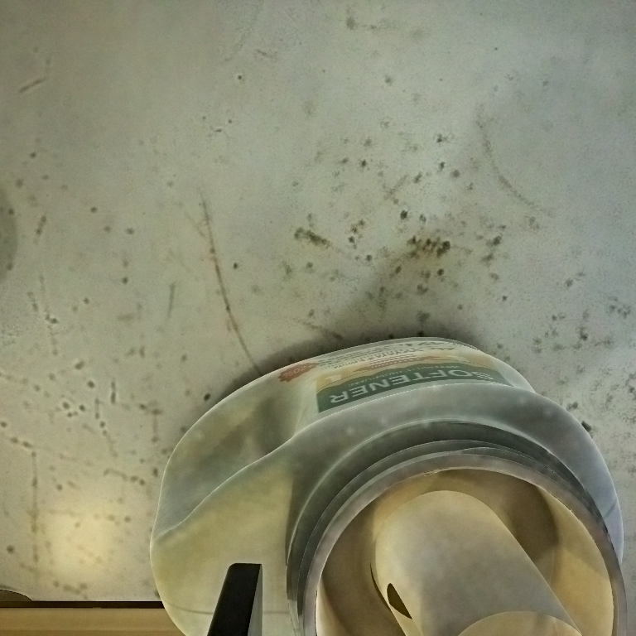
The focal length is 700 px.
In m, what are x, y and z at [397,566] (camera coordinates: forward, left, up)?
(0.152, -0.017, -0.054)

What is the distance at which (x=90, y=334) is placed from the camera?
32.7cm

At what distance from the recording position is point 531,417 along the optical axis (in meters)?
0.170

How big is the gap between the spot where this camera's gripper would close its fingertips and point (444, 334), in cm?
18.1

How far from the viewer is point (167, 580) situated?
190mm

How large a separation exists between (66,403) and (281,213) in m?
0.135

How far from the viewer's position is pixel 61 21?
1.043 feet

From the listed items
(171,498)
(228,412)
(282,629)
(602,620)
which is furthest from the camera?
(228,412)

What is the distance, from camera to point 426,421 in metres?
0.158

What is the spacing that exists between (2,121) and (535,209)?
0.818 feet

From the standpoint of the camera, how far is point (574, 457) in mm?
168

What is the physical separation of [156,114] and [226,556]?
219 mm

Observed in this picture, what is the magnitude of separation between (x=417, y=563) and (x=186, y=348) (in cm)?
20.4

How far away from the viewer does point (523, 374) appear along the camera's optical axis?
0.328 m

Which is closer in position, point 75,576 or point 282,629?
point 282,629

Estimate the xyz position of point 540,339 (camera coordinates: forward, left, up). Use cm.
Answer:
(32.7, -10.4, -1.0)

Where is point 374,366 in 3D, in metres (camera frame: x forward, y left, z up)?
(0.243, -0.020, -0.017)

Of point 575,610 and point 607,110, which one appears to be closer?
point 575,610

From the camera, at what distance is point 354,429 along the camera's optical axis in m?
0.168

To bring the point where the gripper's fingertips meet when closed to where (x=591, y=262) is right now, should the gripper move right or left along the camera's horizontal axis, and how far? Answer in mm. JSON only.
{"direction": "right", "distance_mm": 95}

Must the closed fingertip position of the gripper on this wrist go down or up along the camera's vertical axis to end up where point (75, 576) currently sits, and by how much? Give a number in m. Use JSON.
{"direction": "down", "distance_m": 0.063}

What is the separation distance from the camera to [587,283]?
0.324 metres

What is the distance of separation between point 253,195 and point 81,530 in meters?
0.179

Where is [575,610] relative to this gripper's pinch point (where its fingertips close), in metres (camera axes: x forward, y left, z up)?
(0.003, -0.028, -0.006)

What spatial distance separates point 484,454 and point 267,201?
0.207 m

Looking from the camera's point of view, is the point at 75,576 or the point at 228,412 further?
the point at 75,576

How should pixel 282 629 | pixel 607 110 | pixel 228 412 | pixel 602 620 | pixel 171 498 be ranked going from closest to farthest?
pixel 602 620
pixel 282 629
pixel 171 498
pixel 228 412
pixel 607 110
